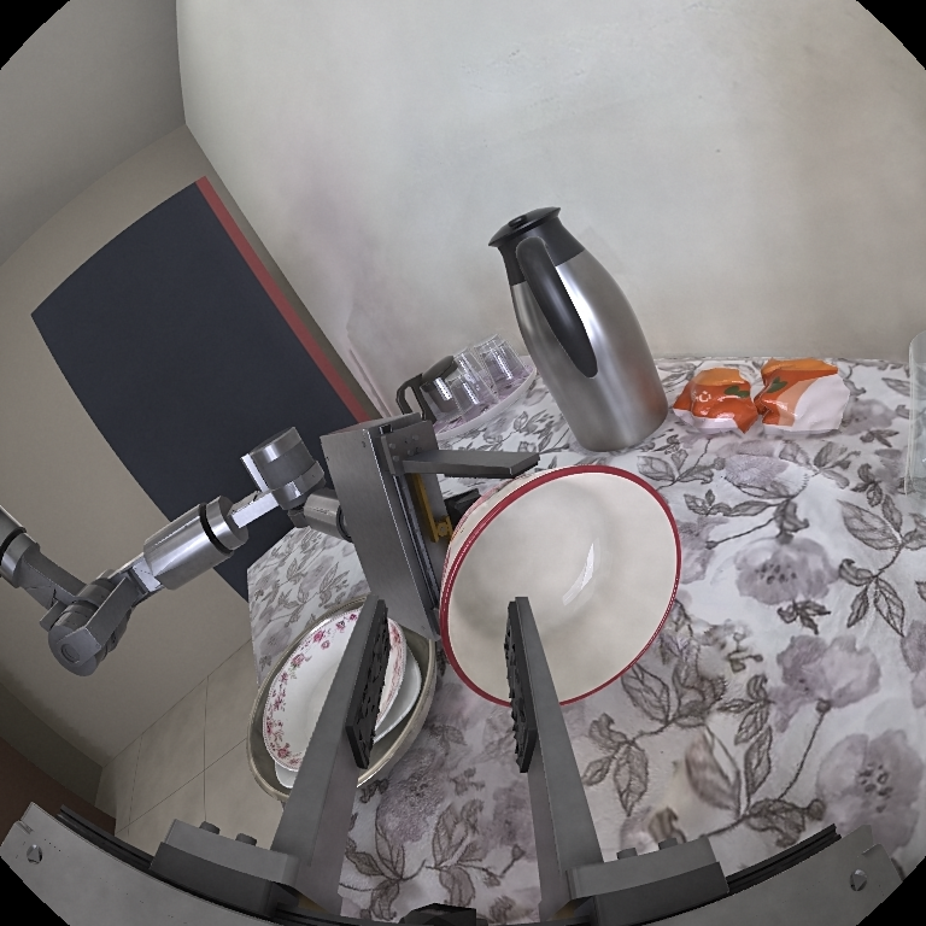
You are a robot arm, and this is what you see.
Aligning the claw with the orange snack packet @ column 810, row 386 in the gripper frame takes 33.8 centimetres to the right and 6.6 centimetres up.
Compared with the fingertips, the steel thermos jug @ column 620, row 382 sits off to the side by 16.7 centimetres to the right.
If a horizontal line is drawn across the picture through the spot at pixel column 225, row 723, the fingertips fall above it.
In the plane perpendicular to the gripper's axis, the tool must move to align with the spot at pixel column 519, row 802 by 4.0 centimetres to the right and 17.1 centimetres down.
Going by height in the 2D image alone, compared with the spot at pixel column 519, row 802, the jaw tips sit higher.
